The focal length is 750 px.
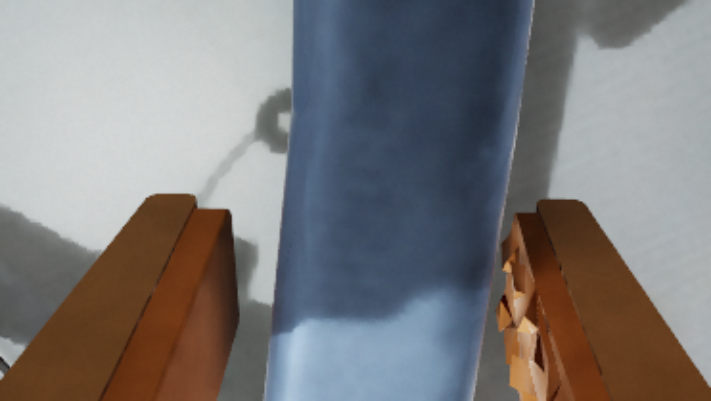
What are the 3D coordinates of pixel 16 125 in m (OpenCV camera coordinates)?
(-0.047, -0.011, 0.108)

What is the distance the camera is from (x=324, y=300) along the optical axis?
0.192ft

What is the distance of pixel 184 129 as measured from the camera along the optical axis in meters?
0.107

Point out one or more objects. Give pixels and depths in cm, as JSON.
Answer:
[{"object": "blue cutting pliers", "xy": [420, 227], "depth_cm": 5.5}]

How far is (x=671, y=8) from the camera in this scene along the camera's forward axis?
0.096m

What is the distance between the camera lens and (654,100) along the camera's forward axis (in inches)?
4.00

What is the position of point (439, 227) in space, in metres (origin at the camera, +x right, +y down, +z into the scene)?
(0.006, 0.002, 0.055)

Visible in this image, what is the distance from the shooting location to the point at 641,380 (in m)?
0.045

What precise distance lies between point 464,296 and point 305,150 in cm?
1.7

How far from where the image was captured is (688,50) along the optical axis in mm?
98

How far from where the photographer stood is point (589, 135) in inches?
4.11

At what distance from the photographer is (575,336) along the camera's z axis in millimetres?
50
